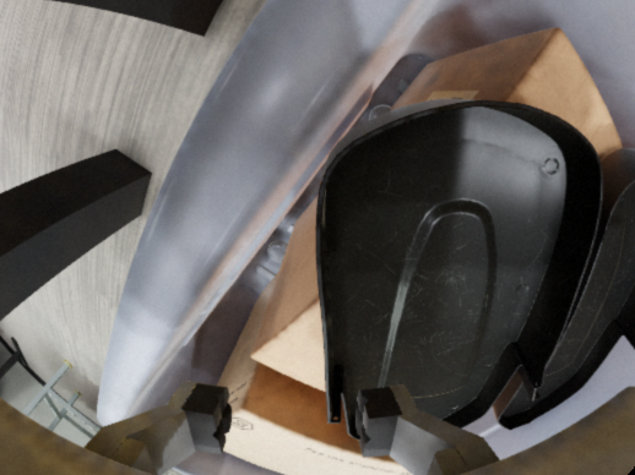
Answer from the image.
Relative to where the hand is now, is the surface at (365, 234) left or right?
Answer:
Right.
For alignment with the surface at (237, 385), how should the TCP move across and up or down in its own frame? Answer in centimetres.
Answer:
Left 6.4 centimetres; down 11.5 centimetres.
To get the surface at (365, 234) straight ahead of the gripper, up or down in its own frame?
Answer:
Up.
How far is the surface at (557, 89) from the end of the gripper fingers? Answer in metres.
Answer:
Roughly 0.190 metres.
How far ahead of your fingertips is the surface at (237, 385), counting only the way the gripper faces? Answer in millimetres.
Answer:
Roughly 164 millimetres.
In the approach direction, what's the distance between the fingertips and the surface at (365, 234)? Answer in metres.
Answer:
Roughly 0.060 metres.
